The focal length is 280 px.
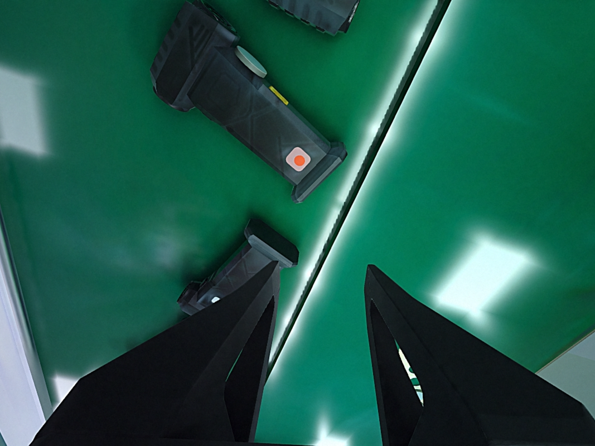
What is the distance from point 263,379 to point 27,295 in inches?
18.47

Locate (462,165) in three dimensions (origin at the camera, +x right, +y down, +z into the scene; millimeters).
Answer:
(145, -51, 232)

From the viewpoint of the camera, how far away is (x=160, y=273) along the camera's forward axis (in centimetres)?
35.6

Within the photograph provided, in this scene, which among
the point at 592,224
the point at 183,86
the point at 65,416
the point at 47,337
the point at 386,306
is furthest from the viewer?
the point at 47,337

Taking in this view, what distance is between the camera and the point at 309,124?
0.23 meters

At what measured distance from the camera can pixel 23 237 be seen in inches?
13.62

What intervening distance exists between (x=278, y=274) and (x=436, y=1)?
0.23 m

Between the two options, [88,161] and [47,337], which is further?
[47,337]

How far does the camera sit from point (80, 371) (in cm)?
48.9

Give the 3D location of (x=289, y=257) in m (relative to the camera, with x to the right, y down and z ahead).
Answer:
(-0.008, 0.036, 0.288)

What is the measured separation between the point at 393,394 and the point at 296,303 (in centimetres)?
28.4

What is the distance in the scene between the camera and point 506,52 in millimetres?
189

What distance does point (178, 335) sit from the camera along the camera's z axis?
0.194 feet

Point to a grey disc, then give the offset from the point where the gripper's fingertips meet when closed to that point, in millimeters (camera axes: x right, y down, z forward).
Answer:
(257, 69), offset (-39, -133, 86)

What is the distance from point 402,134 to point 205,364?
0.23 metres

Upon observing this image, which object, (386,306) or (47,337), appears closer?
(386,306)

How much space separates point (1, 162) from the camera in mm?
297

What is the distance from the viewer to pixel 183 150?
0.27 metres
